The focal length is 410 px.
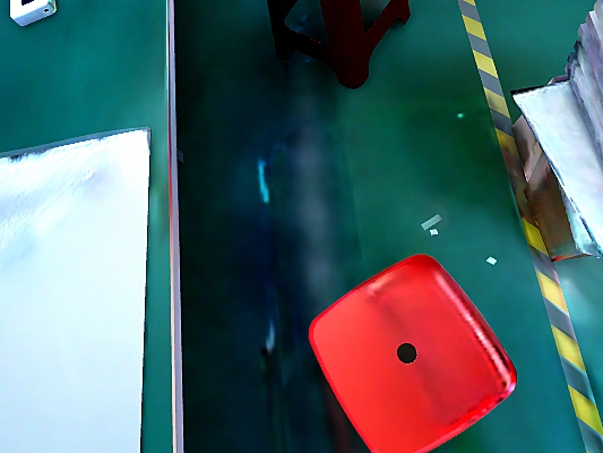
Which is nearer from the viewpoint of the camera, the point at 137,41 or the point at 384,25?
the point at 137,41

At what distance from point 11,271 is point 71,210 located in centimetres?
10.9

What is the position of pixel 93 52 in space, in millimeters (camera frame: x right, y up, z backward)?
(-320, 268, -649)

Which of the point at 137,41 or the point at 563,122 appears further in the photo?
the point at 563,122

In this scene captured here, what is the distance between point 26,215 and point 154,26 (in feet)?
1.092

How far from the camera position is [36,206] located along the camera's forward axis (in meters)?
0.581

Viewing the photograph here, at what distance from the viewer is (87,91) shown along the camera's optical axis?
628 millimetres

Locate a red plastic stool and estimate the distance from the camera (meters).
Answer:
(353, 366), 0.731 meters

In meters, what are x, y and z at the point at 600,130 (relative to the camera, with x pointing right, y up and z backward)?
(0.628, 0.201, -0.826)

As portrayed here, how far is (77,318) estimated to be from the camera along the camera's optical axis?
516 mm

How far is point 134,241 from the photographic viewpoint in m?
0.530

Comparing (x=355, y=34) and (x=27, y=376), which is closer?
(x=27, y=376)

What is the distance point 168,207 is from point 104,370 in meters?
0.206

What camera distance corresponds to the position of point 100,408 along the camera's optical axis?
0.477 meters

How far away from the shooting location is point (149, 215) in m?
0.540

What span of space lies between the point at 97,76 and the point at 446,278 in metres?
0.665

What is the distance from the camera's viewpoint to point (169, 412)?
0.460m

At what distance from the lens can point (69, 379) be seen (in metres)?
0.495
